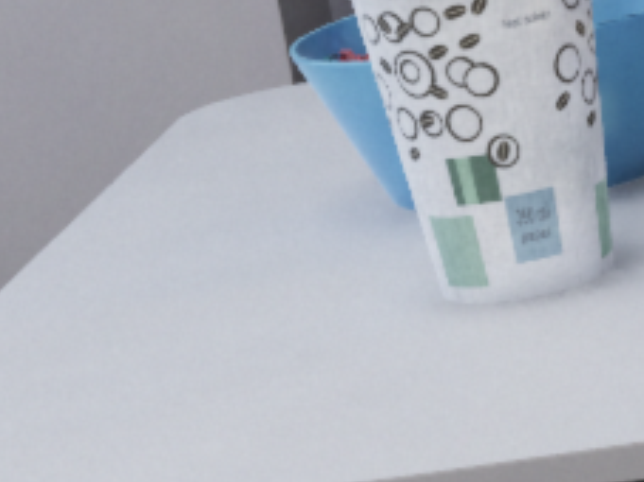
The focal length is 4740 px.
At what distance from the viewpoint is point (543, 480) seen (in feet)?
4.616

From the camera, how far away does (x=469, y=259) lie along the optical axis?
1627 millimetres

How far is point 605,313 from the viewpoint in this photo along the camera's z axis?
1.579m

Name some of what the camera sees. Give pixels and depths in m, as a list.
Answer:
- paper cup [503,140]: 1.609 m

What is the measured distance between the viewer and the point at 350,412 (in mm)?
1510

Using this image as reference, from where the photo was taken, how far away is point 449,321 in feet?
5.295

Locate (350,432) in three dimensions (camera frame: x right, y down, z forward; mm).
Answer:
(9, 60, 1483)

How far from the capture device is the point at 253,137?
2.062 m

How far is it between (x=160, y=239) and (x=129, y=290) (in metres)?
0.092

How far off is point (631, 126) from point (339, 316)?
0.176 metres

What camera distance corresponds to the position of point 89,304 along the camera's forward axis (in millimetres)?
1766

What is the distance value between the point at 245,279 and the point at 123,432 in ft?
0.719

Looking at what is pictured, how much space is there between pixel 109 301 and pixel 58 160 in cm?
75.5

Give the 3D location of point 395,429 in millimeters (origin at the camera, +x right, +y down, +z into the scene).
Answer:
(23, 59, 1475)

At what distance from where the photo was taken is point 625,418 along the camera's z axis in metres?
1.431
